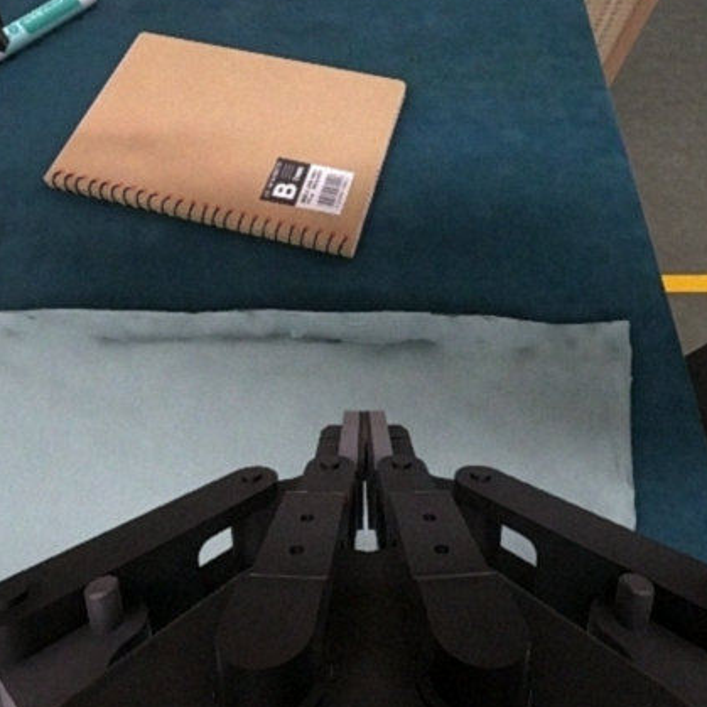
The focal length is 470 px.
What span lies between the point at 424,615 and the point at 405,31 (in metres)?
0.431

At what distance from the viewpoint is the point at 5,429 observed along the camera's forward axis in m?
0.254

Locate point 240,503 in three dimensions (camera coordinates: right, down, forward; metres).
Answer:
(-0.024, 0.032, 0.099)

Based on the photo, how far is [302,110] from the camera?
335 mm

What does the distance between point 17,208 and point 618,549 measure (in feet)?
1.252

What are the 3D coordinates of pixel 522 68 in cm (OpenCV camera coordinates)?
(12.9, -21.7, 36.2)

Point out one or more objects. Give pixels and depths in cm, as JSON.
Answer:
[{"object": "brown spiral notebook", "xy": [313, 139], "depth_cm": 32.5}]

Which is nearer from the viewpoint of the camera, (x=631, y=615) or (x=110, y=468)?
(x=631, y=615)

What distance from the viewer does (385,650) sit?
63mm

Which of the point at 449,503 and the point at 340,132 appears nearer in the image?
the point at 449,503

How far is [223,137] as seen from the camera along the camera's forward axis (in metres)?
0.327

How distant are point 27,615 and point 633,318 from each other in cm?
31.1

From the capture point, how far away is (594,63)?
363 mm

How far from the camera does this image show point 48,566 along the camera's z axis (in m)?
0.080

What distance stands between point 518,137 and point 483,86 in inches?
2.11

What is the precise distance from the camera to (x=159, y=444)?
24.7cm

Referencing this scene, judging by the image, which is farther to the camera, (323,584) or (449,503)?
(449,503)

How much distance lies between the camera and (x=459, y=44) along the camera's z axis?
37.2 centimetres
